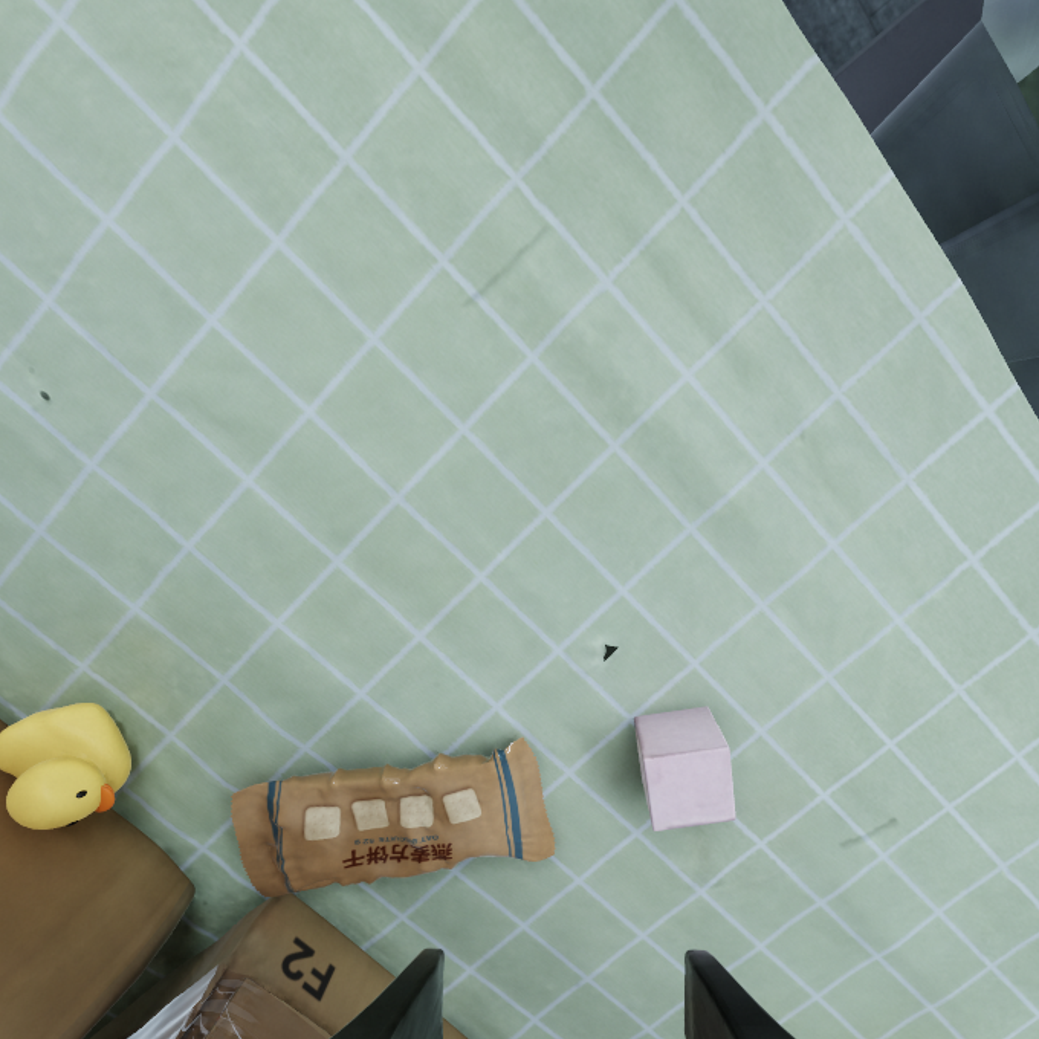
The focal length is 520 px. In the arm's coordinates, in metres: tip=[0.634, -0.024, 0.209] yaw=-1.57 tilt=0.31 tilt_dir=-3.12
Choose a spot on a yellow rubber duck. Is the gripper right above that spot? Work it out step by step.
Yellow rubber duck: at (72, 754)
Where the gripper would land: (568, 735)
Offset right in the image: about -0.209 m
Offset up in the image: about 0.006 m (as if seen from straight overhead; perspective puts the point's pixel below the landing spot)
Image right, in the arm's axes = (cos(yaw), sin(yaw)) = (cos(-1.57), sin(-1.57)) = (0.001, -1.000)
Image up, in the arm's axes = (-sin(yaw), cos(yaw)) = (1.000, 0.001)
Move = offset right * image right + offset up * image up = -0.209 * (0.001, -1.000) + 0.006 * (1.000, 0.001) = (0.006, 0.209) m
Target = tip + move = (0.634, -0.024) + (0.006, 0.209) = (0.640, 0.185) m
Length of the move = sqrt(0.006^2 + 0.209^2) = 0.209 m
Lined up (within 0.02 m)? 0.209 >= 0.02, so no
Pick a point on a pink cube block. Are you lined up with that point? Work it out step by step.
Pink cube block: at (679, 773)
Where the gripper would land: (568, 735)
Offset right in the image: about 0.044 m
Offset up in the image: about 0.004 m
Image right, in the arm's axes = (cos(yaw), sin(yaw)) = (cos(-1.57), sin(-1.57)) = (0.001, -1.000)
Image up, in the arm's axes = (-sin(yaw), cos(yaw)) = (1.000, 0.001)
Move = offset right * image right + offset up * image up = 0.044 * (0.001, -1.000) + 0.004 * (1.000, 0.001) = (0.004, -0.044) m
Target = tip + move = (0.634, -0.024) + (0.004, -0.044) = (0.638, -0.068) m
Length of the move = sqrt(0.004^2 + (-0.044)^2) = 0.044 m
Lined up (within 0.02 m)? 0.044 >= 0.02, so no
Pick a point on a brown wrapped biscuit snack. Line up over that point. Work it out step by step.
Brown wrapped biscuit snack: at (401, 839)
Where the gripper would land: (568, 735)
Offset right in the image: about -0.077 m
Offset up in the image: about -0.043 m
Image right, in the arm's axes = (cos(yaw), sin(yaw)) = (cos(-1.57), sin(-1.57)) = (0.001, -1.000)
Image up, in the arm's axes = (-sin(yaw), cos(yaw)) = (1.000, 0.001)
Move = offset right * image right + offset up * image up = -0.077 * (0.001, -1.000) + (-0.043) * (1.000, 0.001) = (-0.043, 0.077) m
Target = tip + move = (0.634, -0.024) + (-0.043, 0.077) = (0.591, 0.053) m
Length of the move = sqrt((-0.043)^2 + 0.077^2) = 0.088 m
Lined up before the move (within 0.02 m)? 0.088 >= 0.02, so no
